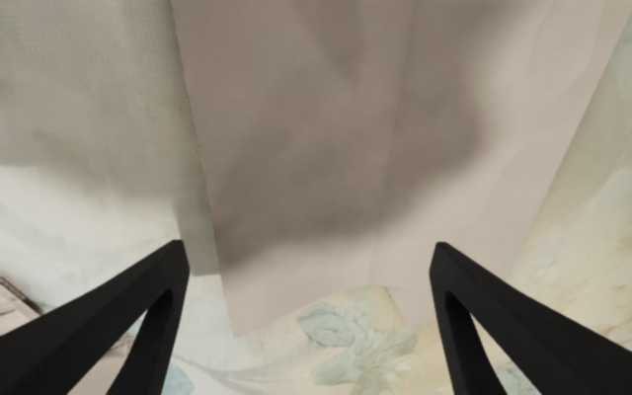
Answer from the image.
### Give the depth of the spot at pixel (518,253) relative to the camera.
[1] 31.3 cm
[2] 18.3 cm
2

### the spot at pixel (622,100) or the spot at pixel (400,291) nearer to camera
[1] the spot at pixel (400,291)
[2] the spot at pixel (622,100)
2

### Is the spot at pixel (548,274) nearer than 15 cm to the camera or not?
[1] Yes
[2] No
2

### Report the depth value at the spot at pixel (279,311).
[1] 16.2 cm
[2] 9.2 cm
1

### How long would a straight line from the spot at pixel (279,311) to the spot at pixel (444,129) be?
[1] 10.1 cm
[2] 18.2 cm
1

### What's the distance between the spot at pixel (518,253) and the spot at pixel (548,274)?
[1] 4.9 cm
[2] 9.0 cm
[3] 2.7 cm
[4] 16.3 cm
3

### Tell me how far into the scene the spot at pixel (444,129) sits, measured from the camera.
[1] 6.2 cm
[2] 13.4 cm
2

